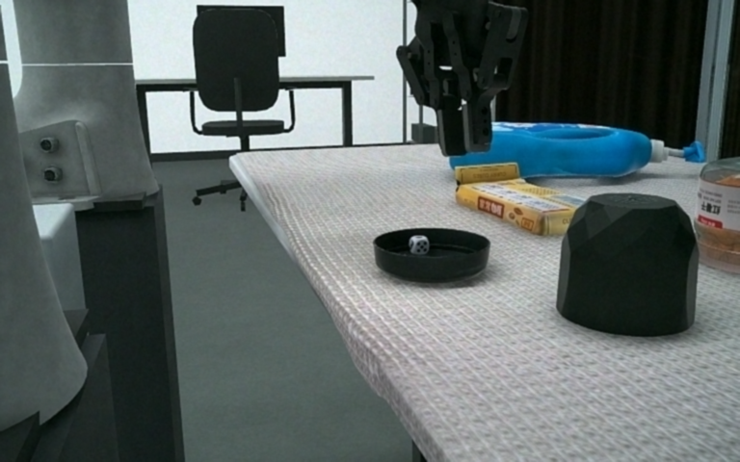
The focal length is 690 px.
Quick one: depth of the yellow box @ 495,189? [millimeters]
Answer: 670
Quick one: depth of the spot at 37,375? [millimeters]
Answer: 275
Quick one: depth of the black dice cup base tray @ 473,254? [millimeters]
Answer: 445
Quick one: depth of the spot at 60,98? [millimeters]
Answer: 687
